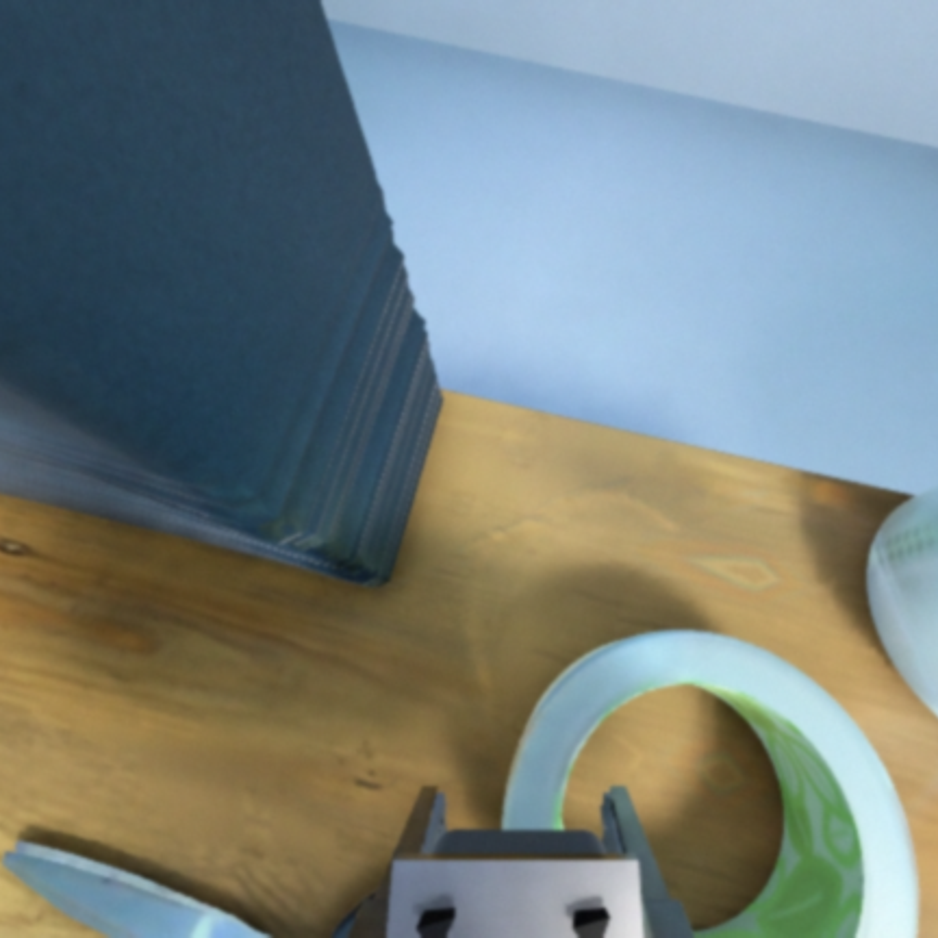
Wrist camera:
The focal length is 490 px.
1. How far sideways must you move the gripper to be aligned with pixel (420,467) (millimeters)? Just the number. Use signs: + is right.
-46
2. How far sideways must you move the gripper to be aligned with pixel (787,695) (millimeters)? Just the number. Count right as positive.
75
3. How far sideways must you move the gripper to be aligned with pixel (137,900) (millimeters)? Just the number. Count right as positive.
-120
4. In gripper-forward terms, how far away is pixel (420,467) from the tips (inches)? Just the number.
3
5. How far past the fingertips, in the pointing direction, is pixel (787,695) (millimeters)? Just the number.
6
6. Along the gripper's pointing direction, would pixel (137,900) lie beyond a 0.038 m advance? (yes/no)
No.
